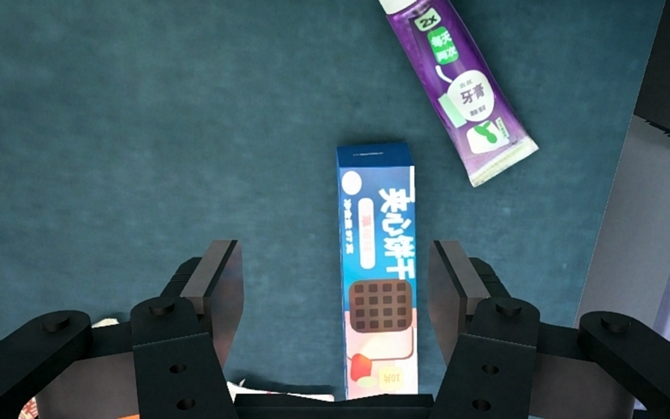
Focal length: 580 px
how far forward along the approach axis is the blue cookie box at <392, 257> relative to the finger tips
about 21.5 centimeters

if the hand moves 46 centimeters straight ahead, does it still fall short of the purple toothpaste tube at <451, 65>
no

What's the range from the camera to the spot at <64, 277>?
about 43.6 centimeters

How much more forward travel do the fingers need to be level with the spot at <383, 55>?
about 25.2 centimeters

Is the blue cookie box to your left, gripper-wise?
no

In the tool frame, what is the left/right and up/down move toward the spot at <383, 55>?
3.1 centimeters to the right, 4.5 centimeters up

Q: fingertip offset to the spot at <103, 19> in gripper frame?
14.9 centimeters to the left, 6.8 centimeters up, 24.4 centimeters forward

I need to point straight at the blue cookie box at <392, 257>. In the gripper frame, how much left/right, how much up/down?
3.7 centimeters to the right, 8.4 centimeters down

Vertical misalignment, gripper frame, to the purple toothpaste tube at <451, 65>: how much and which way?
4.0 centimeters up

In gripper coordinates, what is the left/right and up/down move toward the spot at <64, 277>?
20.6 centimeters to the left, 11.7 centimeters down

